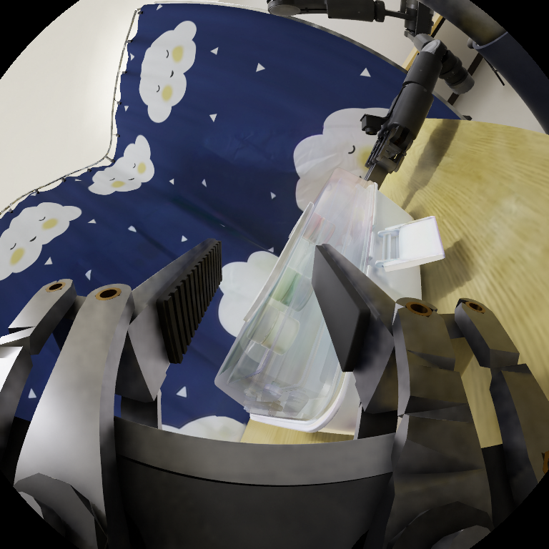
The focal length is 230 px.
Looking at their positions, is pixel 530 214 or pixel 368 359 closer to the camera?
pixel 368 359

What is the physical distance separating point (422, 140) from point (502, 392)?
463mm

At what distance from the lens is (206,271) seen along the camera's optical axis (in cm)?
8.4

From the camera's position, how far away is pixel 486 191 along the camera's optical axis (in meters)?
0.13

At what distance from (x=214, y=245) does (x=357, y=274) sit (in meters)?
0.06

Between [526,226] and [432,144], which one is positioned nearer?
[526,226]

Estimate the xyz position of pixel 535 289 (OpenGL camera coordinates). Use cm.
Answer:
(14.0, -0.8, -6.7)

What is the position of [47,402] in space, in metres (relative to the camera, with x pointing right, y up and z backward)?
(-0.025, -0.014, -0.014)

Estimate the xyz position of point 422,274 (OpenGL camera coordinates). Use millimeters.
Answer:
(138, 0, -185)

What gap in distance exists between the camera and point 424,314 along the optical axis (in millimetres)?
38

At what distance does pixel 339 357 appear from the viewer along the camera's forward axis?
62 mm

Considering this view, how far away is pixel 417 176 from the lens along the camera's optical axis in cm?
28.4

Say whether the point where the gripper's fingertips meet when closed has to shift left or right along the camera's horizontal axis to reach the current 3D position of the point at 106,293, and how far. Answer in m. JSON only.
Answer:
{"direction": "left", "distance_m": 0.032}

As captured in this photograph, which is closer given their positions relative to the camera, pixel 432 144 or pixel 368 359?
pixel 368 359

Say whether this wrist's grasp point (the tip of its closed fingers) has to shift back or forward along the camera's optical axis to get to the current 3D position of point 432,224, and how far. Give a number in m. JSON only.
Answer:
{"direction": "forward", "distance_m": 0.030}

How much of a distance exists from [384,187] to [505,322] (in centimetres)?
40.4

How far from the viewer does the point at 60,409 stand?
0.01m

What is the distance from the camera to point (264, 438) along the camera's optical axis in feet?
0.96

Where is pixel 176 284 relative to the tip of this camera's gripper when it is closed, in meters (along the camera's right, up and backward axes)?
(-0.023, -0.009, 0.055)

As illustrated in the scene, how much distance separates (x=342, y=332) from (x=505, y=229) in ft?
0.51

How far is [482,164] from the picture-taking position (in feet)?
0.47

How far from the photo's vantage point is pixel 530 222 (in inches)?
3.13

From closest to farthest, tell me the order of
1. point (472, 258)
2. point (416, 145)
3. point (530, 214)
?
point (530, 214) < point (472, 258) < point (416, 145)

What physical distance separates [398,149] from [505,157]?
0.509 feet

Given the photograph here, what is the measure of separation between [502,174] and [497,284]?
0.10 metres

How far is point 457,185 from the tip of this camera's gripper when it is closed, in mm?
224

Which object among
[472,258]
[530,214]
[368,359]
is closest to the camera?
[368,359]
